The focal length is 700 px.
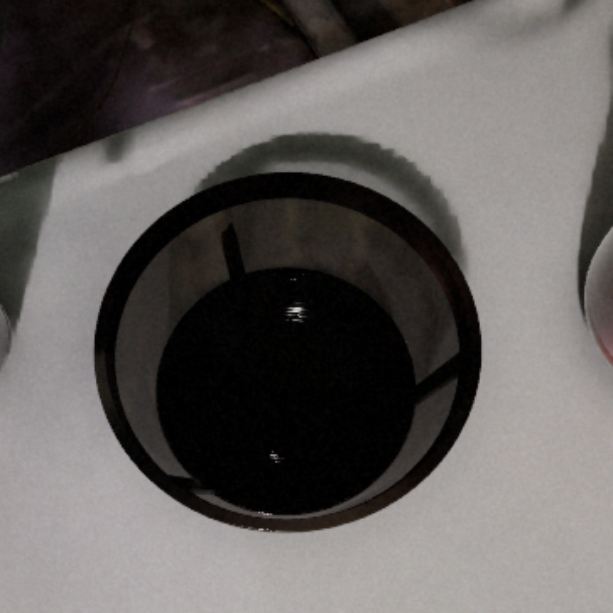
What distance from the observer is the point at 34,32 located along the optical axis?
1386mm

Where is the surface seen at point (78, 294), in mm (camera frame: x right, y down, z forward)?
(-72, -4, 219)

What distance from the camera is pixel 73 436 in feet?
0.665

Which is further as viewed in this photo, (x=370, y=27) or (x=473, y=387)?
(x=370, y=27)

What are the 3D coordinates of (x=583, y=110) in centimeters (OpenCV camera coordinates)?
(9.5, -6.7, 24.6)

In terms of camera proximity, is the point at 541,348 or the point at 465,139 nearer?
the point at 541,348

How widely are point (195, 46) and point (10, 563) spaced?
133.1cm

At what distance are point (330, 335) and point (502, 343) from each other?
0.053 m

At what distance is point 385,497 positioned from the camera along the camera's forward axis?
15.1 cm

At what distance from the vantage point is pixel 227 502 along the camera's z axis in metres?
0.195

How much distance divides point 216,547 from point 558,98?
0.187m

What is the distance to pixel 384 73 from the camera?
0.817 ft

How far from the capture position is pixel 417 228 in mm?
175

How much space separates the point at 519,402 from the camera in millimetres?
209

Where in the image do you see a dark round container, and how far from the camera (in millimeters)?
[301,401], 205 millimeters

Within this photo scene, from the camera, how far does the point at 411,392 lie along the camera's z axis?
206 mm

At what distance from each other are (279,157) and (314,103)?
0.080 feet

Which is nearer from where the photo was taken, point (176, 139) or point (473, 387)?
point (473, 387)
